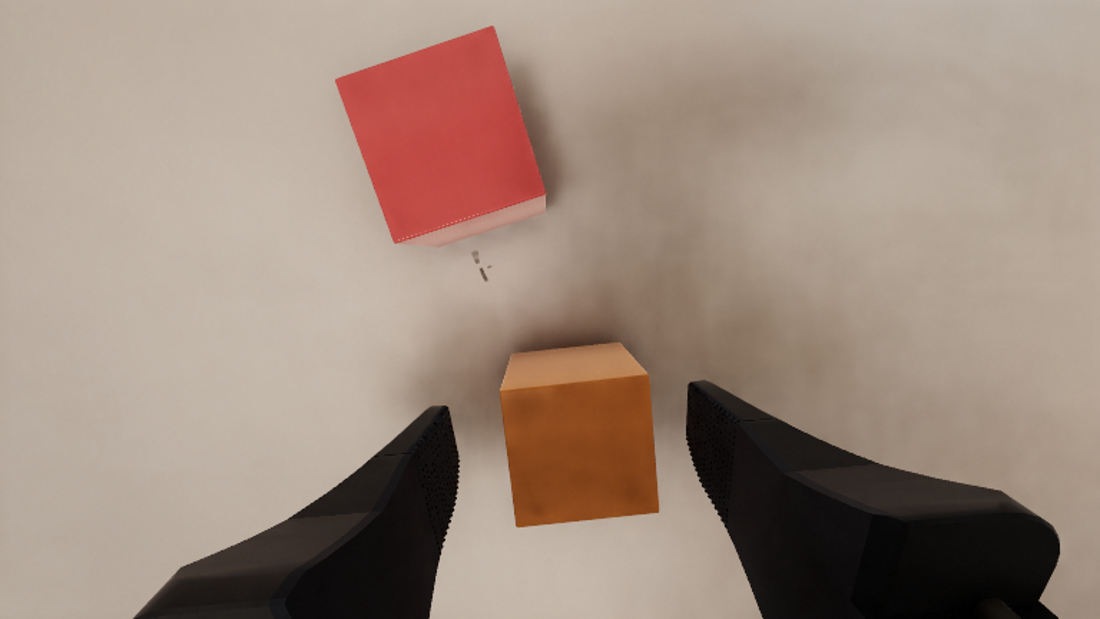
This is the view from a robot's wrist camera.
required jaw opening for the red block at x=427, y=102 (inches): 1.6
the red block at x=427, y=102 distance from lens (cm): 9.1
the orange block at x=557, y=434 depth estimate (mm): 103
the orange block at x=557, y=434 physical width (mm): 40
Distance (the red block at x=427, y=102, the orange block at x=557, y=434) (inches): 3.5
